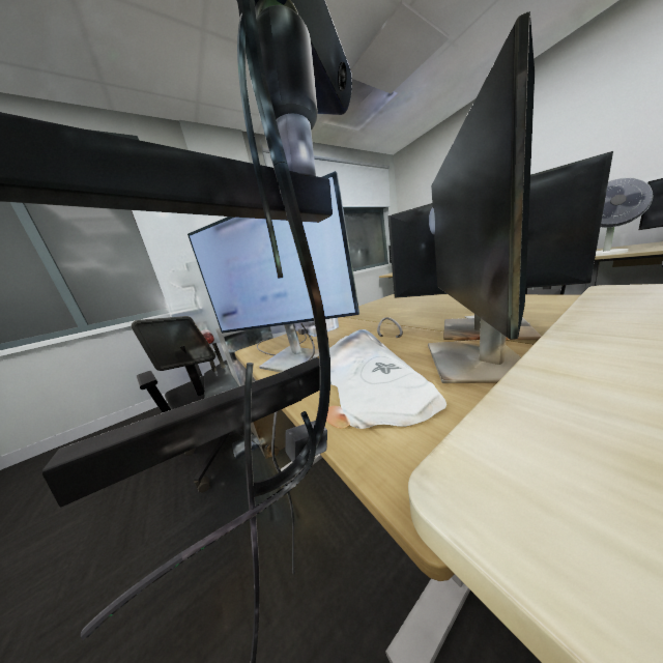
What's the distance from my viewpoint to pixel column 118, row 643? Answer: 705 millimetres
What's the distance from my viewpoint to the monitor @ column 481, row 251? Answer: 358 millimetres
What's the distance from my viewpoint to pixel column 529, row 47? Answer: 217 millimetres
What's the distance from my viewpoint to the white bag @ column 382, row 385? Answer: 487 millimetres
What's the distance from my viewpoint to pixel column 356, row 518? Answer: 924 millimetres
What's the distance from my viewpoint to pixel column 116, row 433? Answer: 119 millimetres
